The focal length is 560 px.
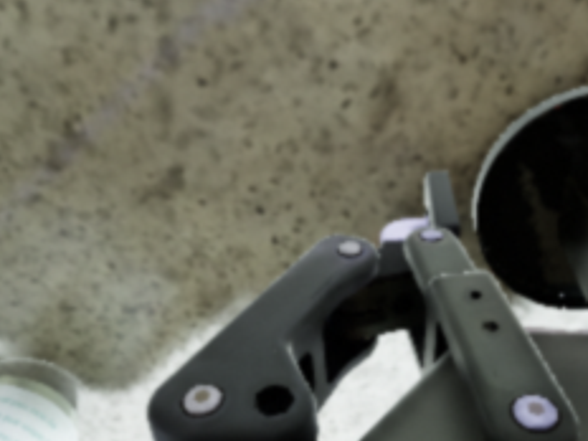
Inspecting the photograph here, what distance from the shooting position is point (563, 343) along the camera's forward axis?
89 millimetres

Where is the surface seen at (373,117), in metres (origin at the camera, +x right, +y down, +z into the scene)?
(0.025, -0.031, 0.167)

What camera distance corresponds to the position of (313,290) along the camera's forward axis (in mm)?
108

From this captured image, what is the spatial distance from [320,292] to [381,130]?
77 millimetres

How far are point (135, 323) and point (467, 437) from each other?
164mm

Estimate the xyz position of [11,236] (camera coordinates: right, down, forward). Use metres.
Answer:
(-0.090, 0.005, 0.208)

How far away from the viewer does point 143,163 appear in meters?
0.187

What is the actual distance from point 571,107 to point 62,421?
0.665 feet

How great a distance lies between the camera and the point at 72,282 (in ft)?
0.702

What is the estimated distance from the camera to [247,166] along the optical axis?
0.182 meters

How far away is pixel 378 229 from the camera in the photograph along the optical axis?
7.27 inches

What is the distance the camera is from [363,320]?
4.83 inches

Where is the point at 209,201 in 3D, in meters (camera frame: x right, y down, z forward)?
(-0.025, -0.006, 0.190)

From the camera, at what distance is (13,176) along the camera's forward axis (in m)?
0.197

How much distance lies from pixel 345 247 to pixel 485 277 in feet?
0.106

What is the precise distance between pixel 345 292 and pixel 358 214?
0.074m

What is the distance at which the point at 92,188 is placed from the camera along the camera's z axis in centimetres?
19.5
